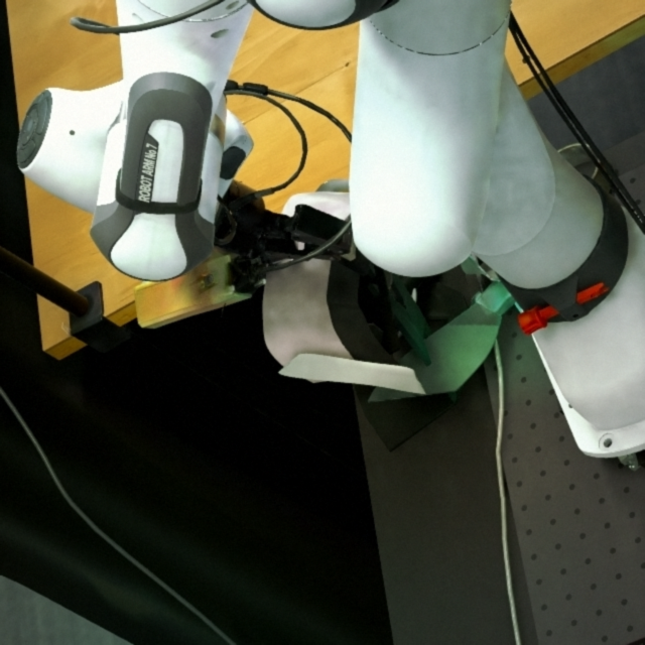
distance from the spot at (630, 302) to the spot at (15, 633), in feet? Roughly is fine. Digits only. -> 6
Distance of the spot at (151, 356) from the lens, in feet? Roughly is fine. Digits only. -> 10
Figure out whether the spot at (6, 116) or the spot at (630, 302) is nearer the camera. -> spot at (630, 302)
